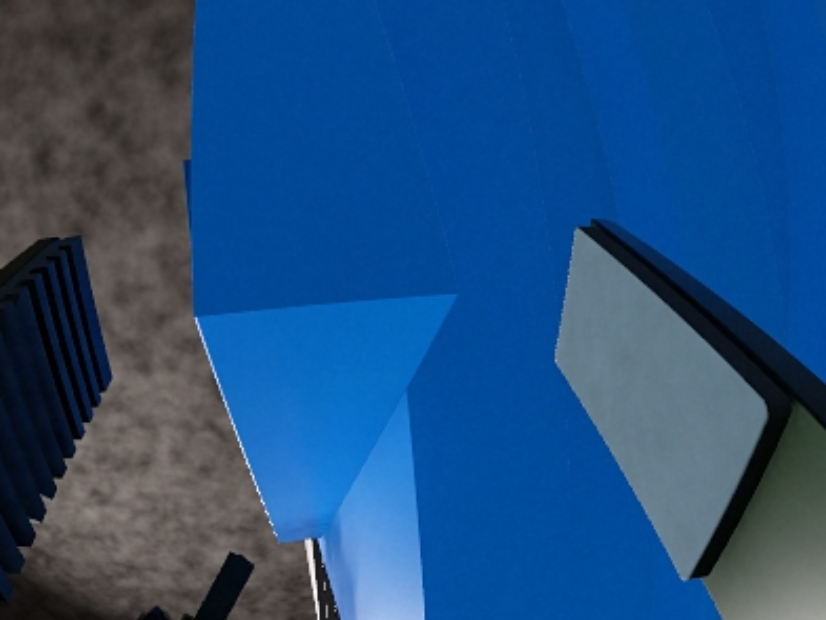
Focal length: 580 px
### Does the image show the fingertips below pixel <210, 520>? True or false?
false

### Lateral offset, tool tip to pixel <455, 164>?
0.03 m to the right

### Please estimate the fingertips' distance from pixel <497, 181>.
roughly 0.06 m

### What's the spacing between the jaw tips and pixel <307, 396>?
roughly 0.03 m

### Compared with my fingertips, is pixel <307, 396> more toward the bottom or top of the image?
bottom

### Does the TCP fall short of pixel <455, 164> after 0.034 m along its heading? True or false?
true

